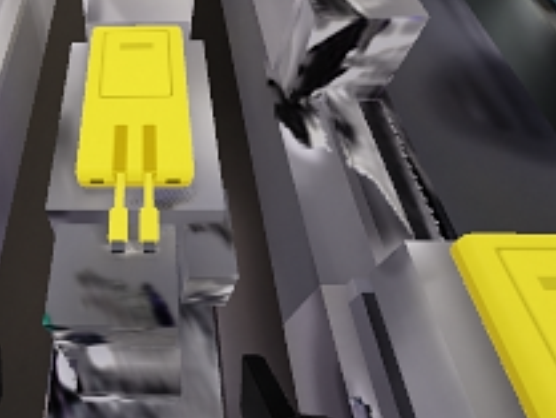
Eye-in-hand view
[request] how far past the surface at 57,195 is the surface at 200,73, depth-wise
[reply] 9.1 cm
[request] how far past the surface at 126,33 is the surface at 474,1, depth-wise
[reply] 26.8 cm
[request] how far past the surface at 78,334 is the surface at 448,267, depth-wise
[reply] 8.0 cm
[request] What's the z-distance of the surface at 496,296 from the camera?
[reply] 23.4 cm
